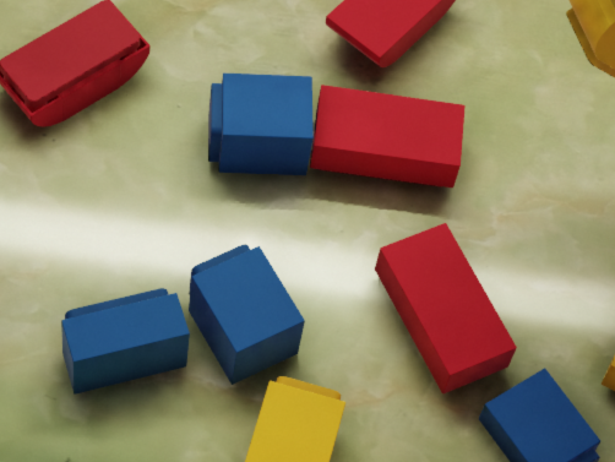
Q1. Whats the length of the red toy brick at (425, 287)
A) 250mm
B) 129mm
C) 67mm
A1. C)

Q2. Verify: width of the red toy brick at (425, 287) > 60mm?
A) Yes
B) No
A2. B)

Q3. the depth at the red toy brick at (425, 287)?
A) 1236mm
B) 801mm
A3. B)

